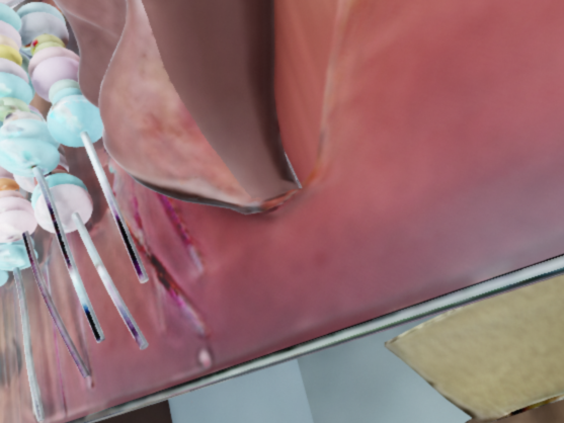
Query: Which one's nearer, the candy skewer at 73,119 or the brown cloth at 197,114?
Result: the brown cloth
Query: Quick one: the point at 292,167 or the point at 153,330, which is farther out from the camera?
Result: the point at 153,330
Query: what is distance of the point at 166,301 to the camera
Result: 8.5 in
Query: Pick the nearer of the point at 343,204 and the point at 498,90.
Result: the point at 498,90
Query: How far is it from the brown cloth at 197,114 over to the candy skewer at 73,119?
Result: 4.3 in
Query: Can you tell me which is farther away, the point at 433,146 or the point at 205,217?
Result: the point at 205,217
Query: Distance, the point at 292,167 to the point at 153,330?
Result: 4.1 in
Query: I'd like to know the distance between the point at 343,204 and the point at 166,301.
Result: 3.9 in
